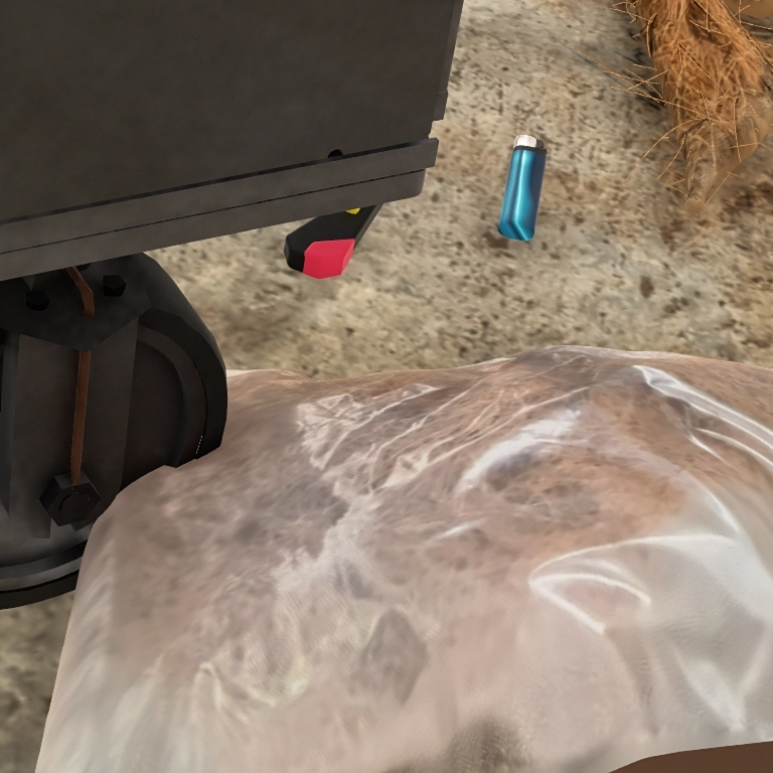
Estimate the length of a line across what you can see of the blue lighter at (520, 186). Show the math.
Physical size: about 1.8 cm
Edge pixels: (506, 184), (541, 191)
Size in pixels = sqrt((541 - 506)^2 + (191 - 184)^2) = 36 px
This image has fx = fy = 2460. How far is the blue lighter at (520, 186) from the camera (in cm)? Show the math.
Depth = focal length * physical size / size in pixels = 2460 * 1.8 / 36 = 123.0 cm
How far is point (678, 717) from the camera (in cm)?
79.4
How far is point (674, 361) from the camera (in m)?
0.936
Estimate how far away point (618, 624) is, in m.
0.804
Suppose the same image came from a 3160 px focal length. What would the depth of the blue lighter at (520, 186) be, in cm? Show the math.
Depth = focal length * physical size / size in pixels = 3160 * 1.8 / 36 = 158.0 cm
